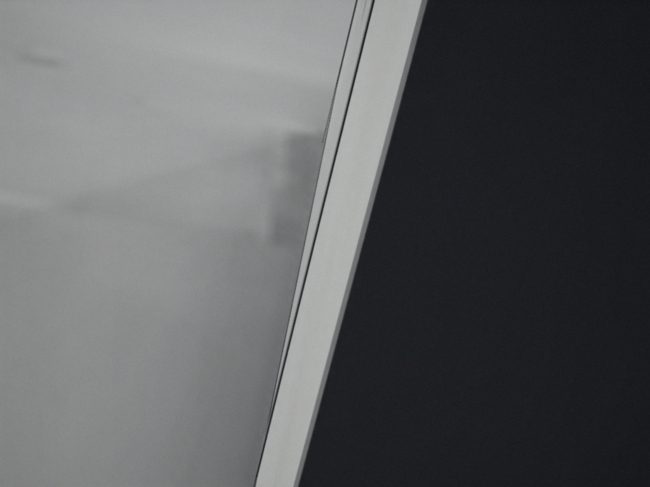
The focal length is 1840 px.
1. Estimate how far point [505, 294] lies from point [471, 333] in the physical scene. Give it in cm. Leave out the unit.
1.3
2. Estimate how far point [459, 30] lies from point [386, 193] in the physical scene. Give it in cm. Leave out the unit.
4.0
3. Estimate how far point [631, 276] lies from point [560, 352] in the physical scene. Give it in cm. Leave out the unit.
2.4
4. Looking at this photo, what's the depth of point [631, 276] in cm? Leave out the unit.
36.6
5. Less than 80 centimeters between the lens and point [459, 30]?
yep
